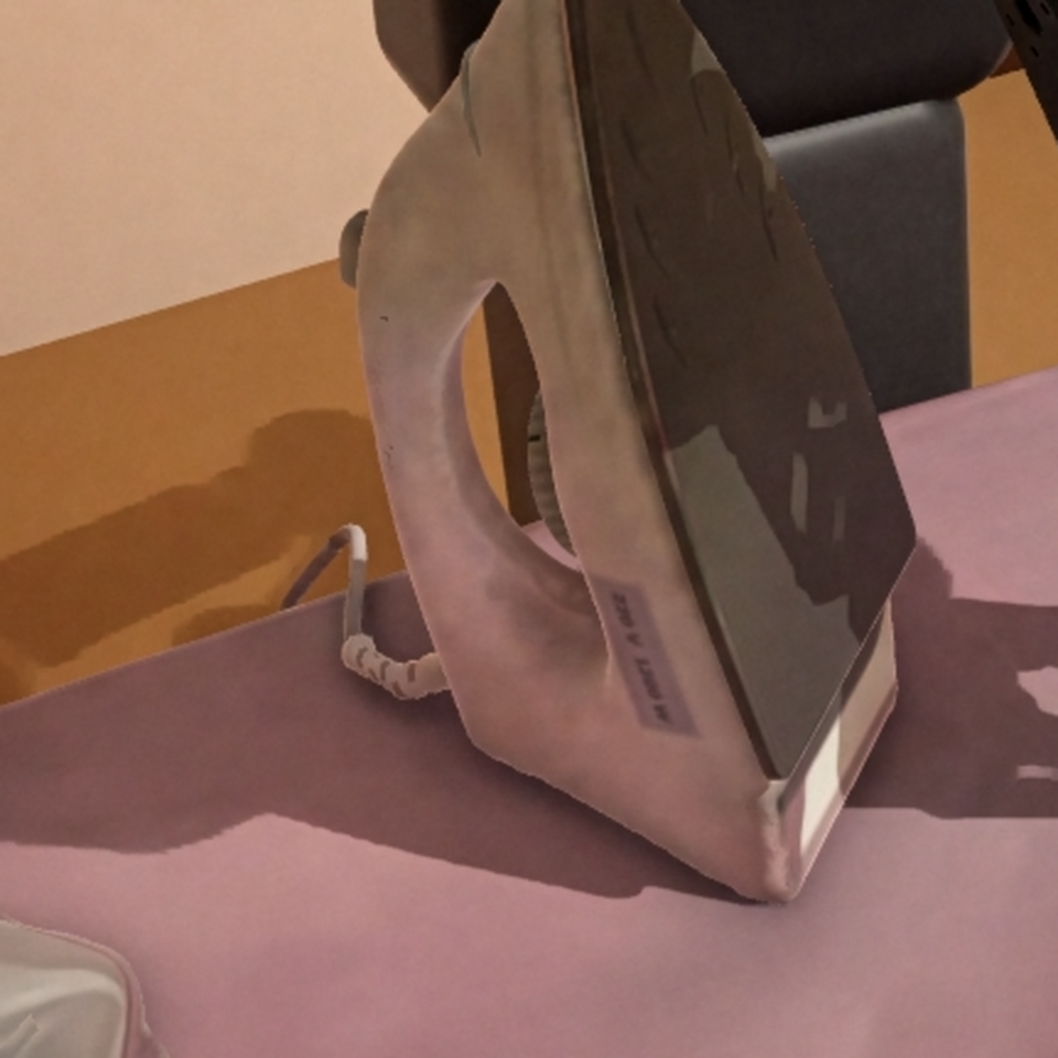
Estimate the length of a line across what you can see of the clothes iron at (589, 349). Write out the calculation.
Actual size ≈ 17.8 cm
Edge pixels: (351, 217), (915, 529)
Apparent size = √((915 − 351)² + (529 − 217)²) = 645 px
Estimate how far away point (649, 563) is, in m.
0.531
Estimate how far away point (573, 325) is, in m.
0.520
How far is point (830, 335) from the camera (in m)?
0.593
